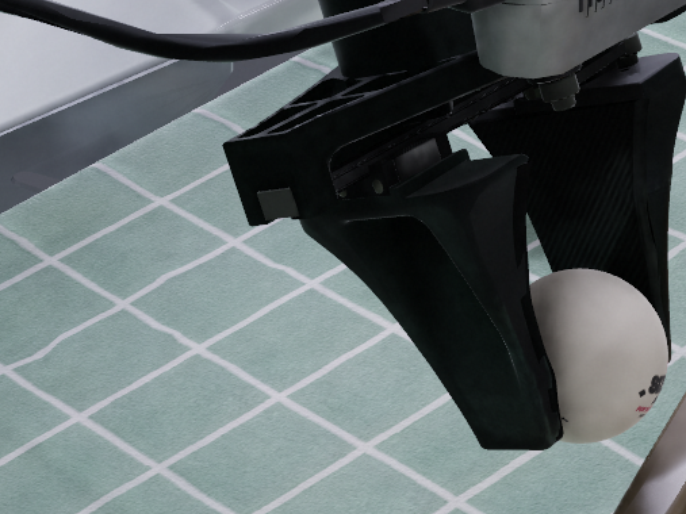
closest between the point at x=102, y=351 and the white table tennis ball at x=616, y=360	the white table tennis ball at x=616, y=360
closest between the point at x=527, y=171 and the point at x=218, y=265	the point at x=527, y=171
closest between the point at x=66, y=99 and the point at x=420, y=275	the point at x=420, y=275
the point at x=181, y=213 distance to camera	945 millimetres
measured depth of the point at x=27, y=425	850 millimetres
